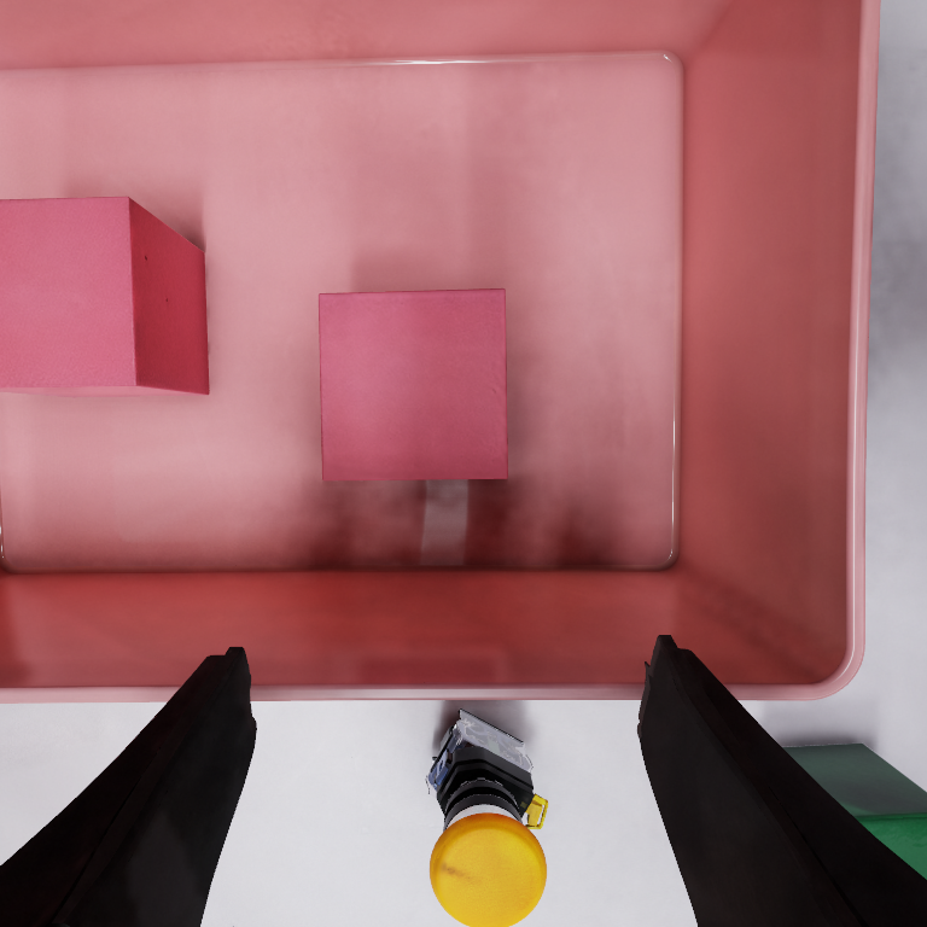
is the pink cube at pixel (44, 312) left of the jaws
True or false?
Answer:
true
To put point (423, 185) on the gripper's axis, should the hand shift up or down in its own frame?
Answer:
up
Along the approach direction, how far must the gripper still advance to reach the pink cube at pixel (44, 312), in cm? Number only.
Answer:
10
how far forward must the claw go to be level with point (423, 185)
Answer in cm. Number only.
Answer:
18
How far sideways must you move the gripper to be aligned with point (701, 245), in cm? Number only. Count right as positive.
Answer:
10
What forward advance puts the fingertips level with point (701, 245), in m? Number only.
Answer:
0.15
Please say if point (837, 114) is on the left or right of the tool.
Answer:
right
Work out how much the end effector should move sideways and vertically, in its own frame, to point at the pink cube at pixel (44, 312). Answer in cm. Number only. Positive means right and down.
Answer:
(-13, -5)
